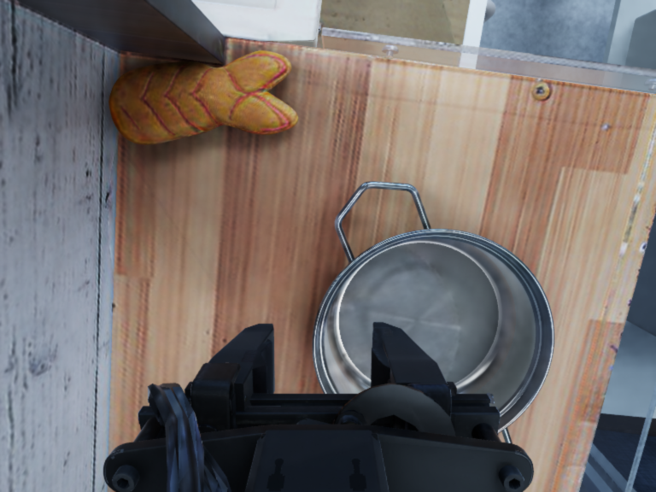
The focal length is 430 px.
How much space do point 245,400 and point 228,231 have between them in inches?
3.92

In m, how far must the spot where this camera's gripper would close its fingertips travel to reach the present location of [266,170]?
0.085

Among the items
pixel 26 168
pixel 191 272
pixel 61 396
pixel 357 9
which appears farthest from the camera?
pixel 357 9

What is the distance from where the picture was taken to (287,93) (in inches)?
7.44

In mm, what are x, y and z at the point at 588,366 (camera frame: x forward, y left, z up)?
(214, -131, -61)

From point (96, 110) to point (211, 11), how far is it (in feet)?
0.209

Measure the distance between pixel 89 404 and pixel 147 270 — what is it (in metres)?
0.067

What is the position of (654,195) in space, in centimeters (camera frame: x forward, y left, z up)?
(19.6, -15.0, 2.3)

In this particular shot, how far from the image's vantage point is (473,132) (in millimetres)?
191

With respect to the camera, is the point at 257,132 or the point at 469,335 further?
the point at 469,335

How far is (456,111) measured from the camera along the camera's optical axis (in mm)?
190

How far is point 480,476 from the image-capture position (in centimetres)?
10.2

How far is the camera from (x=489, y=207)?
0.198 meters

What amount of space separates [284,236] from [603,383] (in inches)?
6.95

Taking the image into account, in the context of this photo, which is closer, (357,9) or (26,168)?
(26,168)

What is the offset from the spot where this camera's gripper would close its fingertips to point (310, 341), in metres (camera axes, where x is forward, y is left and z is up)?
(0.047, 0.007, -0.007)

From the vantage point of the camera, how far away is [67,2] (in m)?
0.120

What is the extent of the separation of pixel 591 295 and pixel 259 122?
6.92 inches

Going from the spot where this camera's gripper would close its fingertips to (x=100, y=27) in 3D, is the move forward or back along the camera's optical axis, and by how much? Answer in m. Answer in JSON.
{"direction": "back", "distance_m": 0.019}

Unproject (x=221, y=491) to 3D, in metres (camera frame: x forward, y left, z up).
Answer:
(0.081, 0.020, -0.047)

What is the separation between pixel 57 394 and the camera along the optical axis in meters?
0.172

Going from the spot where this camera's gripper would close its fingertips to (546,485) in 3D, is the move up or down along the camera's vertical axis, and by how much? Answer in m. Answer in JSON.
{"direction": "down", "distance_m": 0.087}

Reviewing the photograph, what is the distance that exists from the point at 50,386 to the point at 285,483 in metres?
0.130

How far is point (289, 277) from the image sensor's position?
0.206 meters

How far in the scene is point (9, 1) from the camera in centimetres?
12.2

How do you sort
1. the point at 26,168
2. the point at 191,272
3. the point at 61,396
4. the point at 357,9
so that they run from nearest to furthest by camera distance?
the point at 26,168 < the point at 61,396 < the point at 191,272 < the point at 357,9

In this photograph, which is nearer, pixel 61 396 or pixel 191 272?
pixel 61 396
